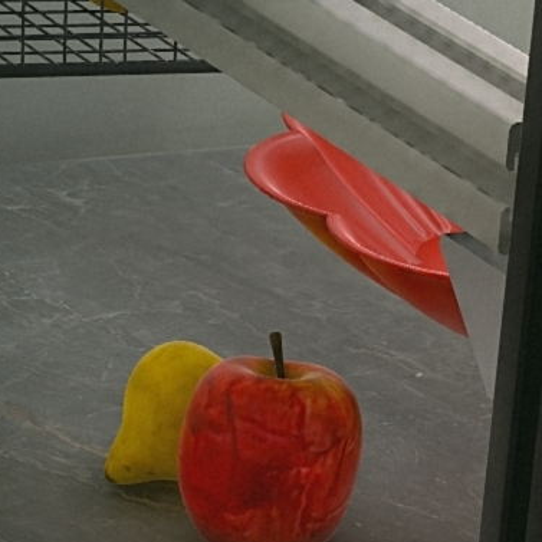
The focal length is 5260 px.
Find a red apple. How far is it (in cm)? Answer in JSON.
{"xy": [266, 486], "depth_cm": 195.6}
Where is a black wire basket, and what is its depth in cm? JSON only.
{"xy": [137, 68], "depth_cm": 154.0}
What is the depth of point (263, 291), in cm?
225.8
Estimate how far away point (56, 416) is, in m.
2.095
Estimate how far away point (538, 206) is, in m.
1.111
